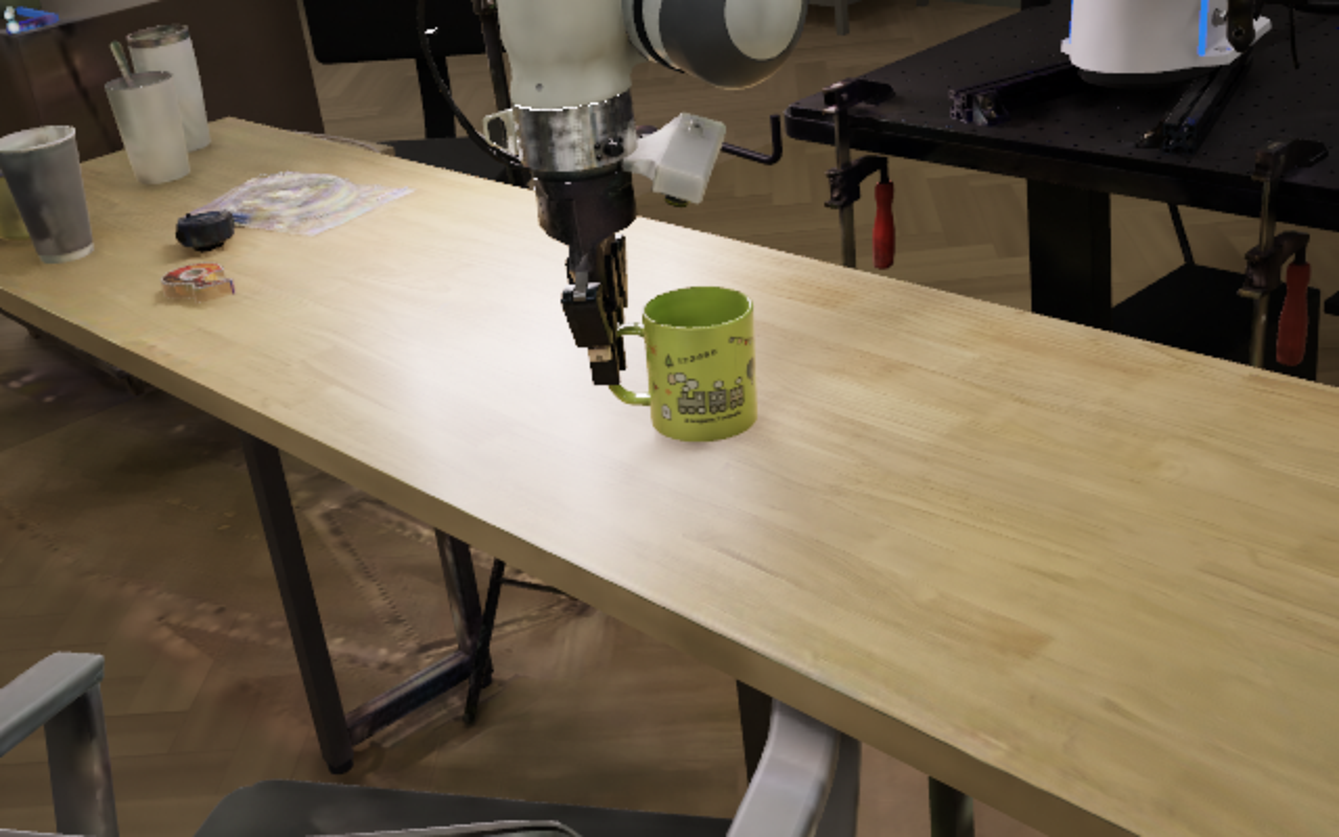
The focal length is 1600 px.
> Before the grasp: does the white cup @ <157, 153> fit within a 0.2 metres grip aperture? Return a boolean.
True
